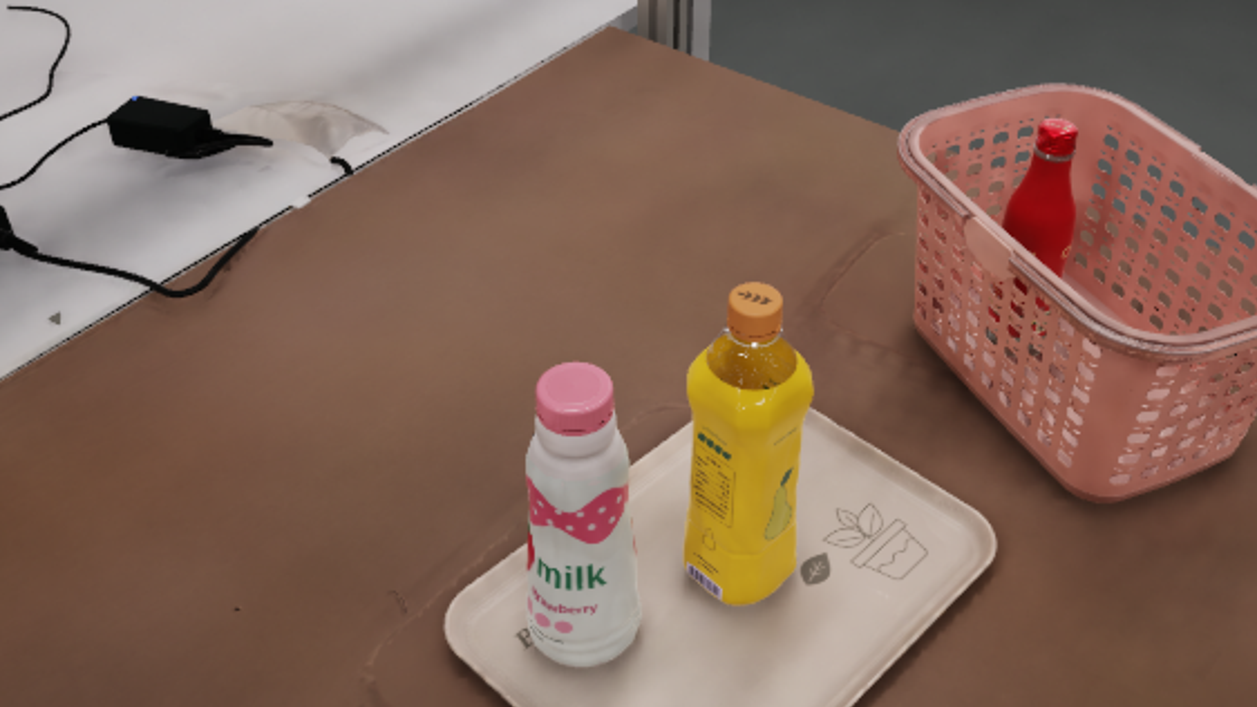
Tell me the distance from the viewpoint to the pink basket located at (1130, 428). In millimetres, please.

842 millimetres

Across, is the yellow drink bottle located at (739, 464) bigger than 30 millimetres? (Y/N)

Y

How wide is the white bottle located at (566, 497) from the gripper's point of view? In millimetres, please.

58 millimetres

